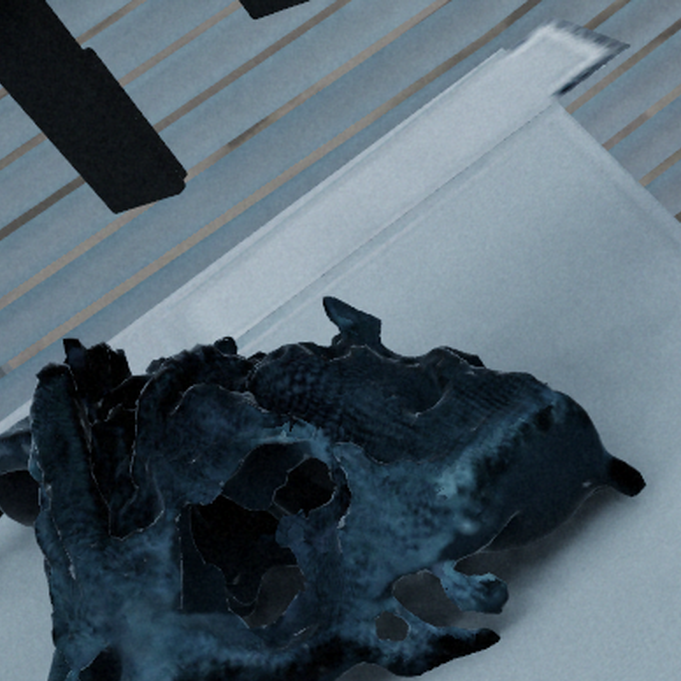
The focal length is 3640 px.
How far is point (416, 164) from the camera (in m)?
1.342
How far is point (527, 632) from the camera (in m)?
1.038
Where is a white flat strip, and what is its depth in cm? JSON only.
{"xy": [344, 225], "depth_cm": 133.5}
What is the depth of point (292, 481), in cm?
108.0
